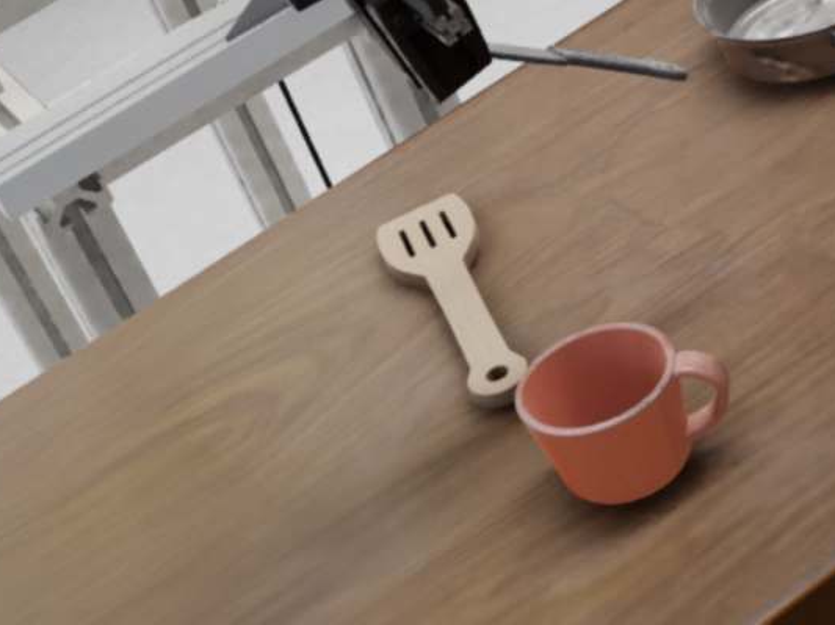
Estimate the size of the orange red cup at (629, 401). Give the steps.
Real size ≈ 6.5 cm
Opposite edges: (548, 457), (701, 352)
Size in the image = √((701 − 548)² + (457 − 352)²) = 186 px
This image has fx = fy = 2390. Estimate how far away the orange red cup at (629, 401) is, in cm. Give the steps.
Distance from the camera = focal length × real size ÷ size in the image = 2390 × 6.5 ÷ 186 = 83.5 cm
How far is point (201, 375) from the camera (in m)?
1.014
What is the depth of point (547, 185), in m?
1.037
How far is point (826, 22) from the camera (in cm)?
105.8
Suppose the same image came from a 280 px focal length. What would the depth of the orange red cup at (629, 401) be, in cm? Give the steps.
Distance from the camera = focal length × real size ÷ size in the image = 280 × 6.5 ÷ 186 = 9.8 cm
